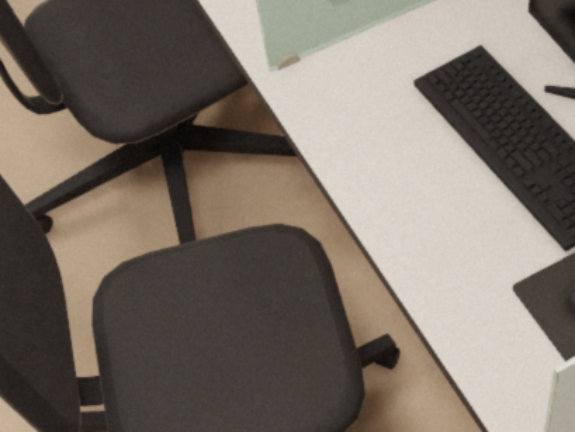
Work out how far the black keyboard @ <494, 99> is from the camera's viewpoint.
(A) 2.06 metres
(B) 0.67 metres
(C) 1.17 metres
(D) 3.61 metres
Answer: A
Tell me the distance from the camera to the surface at <144, 390>.
(A) 1.18 metres
(B) 2.12 metres
(C) 3.83 metres
Answer: B
I need to know: is the surface at <170, 306> over 3.8 metres from the camera?
(A) Yes
(B) No
Answer: B
the depth at the office chair @ <176, 334>?
(A) 1.41 metres
(B) 5.21 metres
(C) 2.18 metres
(D) 3.37 metres
Answer: C
Give the 3D distance separating the black keyboard @ <494, 99> and the office chair @ <176, 334>.
(A) 0.19 metres
(B) 0.37 metres
(C) 0.73 metres
(D) 0.10 metres
Answer: C
Who is nearer to the camera, the surface at <238, 223> or the surface at <62, 322>?
(A) the surface at <238, 223>
(B) the surface at <62, 322>
Answer: B
Depth reading at the surface at <300, 168>?
(A) 9.15 metres
(B) 3.00 metres
(C) 5.23 metres
Answer: B
How far is the surface at <170, 306> away from the surface at <62, 322>?
(A) 0.24 metres
(B) 0.12 metres
Answer: A
